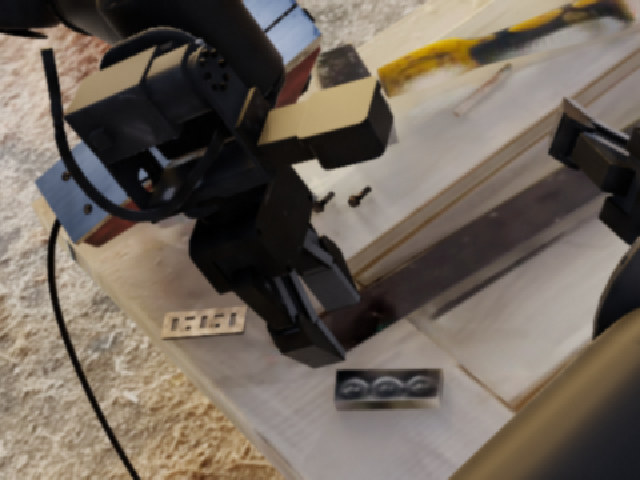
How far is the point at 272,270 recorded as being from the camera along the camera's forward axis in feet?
2.632

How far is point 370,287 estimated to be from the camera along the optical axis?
3.272 ft

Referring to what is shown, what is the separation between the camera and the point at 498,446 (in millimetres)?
459

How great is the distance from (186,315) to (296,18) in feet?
0.837

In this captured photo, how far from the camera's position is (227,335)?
99.9 cm

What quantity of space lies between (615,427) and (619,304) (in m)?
0.075

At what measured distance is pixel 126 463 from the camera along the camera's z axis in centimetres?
132.5

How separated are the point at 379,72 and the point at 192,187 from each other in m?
0.376

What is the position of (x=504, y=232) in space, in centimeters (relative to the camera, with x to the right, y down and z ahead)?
(14.6, -0.6, 100.7)

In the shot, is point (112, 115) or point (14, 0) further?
point (14, 0)

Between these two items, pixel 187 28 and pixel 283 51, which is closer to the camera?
pixel 187 28

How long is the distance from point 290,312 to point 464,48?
38.7 centimetres

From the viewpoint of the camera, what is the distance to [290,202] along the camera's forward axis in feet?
2.724

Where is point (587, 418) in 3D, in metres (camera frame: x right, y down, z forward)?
(0.095, 0.063, 0.454)

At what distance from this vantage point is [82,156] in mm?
1067

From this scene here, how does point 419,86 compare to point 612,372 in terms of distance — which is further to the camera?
point 419,86

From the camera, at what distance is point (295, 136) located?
2.467 ft
